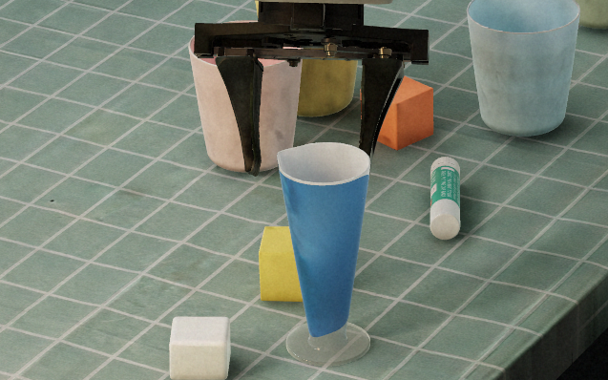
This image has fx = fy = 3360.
Q: Tell me the distance from the viewpoint to the white block seen at (x=200, y=360). (Unit: centimeters) Round it. Number only.
A: 197
Q: Estimate the distance from the camera to the light blue cup seen at (x=519, y=32). (Unit: centimeters) Round it. Number only.
A: 221
Q: How far from the white block seen at (x=200, y=360) is point (x=418, y=314)? (Unit: centimeters) Round it. Number only.
A: 15
Q: What distance is point (x=484, y=31) from the camera at? (Unit: centimeters) Round it. Number only.
A: 222
Q: I want to know how far point (x=557, y=111) is from the camera. (Unit: centimeters) Round it. Number only.
A: 225
